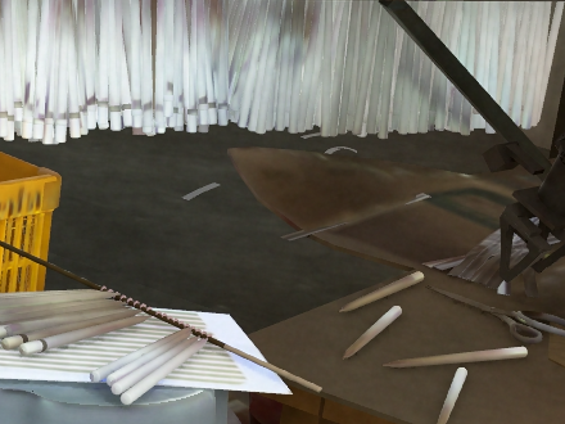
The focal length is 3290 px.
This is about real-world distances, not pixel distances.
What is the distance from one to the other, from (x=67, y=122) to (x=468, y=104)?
576 mm

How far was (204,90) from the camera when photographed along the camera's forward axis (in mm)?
3920

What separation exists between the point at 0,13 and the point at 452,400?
74.0 cm

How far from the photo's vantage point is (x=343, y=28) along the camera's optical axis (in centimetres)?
401.6

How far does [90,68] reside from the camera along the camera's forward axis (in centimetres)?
383.5

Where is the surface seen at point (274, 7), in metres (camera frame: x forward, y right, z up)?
(3.980, -0.010, 0.248)

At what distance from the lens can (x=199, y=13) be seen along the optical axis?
391.7 cm

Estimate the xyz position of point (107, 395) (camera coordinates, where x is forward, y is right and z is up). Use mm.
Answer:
(3056, -163, -170)

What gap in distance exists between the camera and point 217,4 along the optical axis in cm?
395.0

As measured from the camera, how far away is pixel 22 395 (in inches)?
119.12

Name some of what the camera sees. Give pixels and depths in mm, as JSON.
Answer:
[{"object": "thin white stick", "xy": [457, 379], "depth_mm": 3456}, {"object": "scissors", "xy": [523, 314], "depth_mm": 3718}, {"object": "paper strips", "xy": [487, 252], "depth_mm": 3933}]

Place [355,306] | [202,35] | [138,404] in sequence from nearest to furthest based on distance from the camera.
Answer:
1. [138,404]
2. [355,306]
3. [202,35]

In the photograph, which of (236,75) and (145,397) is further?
(236,75)

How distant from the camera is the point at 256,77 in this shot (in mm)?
4009

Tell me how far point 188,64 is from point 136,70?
0.09m

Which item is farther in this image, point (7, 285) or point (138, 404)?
point (7, 285)

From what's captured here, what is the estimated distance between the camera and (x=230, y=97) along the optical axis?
406.8 centimetres

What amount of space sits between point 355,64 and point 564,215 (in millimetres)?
520
